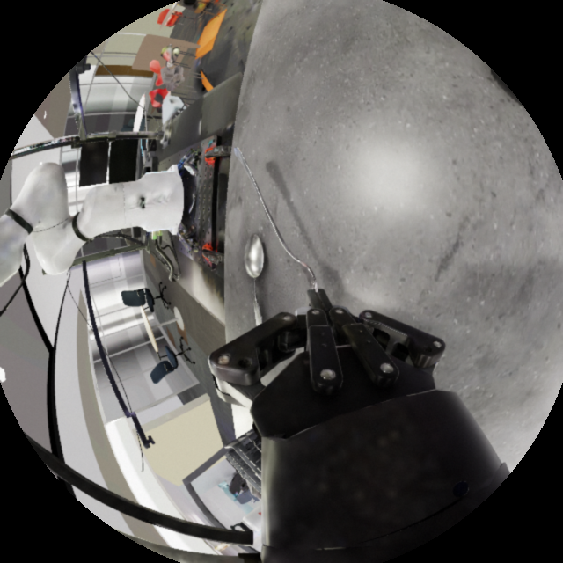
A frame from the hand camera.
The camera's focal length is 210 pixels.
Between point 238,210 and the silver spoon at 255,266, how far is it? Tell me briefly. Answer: approx 3.3 inches
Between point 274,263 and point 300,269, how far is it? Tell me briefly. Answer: approx 1.5 inches
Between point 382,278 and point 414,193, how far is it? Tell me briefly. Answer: approx 2.9 inches
